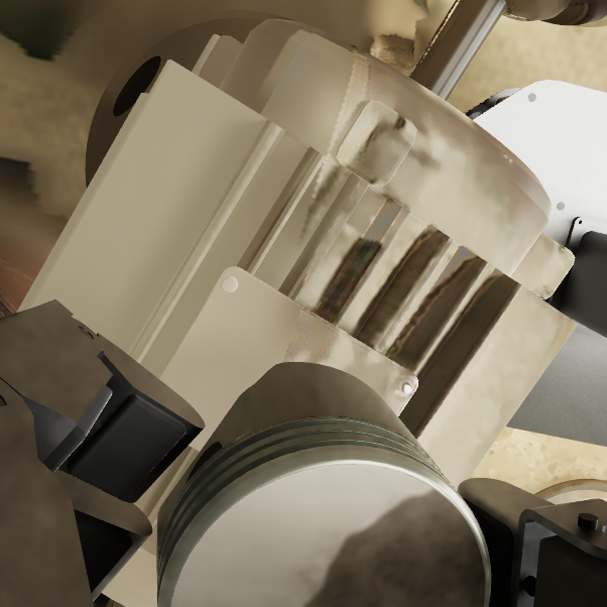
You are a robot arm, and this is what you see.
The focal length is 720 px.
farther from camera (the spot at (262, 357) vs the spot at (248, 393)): The spot at (262, 357).
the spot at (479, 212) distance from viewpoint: 24.4 centimetres.
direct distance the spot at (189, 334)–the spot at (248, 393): 5.7 centimetres.
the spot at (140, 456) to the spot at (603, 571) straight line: 9.3 centimetres.
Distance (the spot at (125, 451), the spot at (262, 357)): 8.1 centimetres.
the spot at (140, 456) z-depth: 15.0 centimetres.
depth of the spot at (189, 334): 22.1 centimetres.
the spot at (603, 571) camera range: 13.3 centimetres.
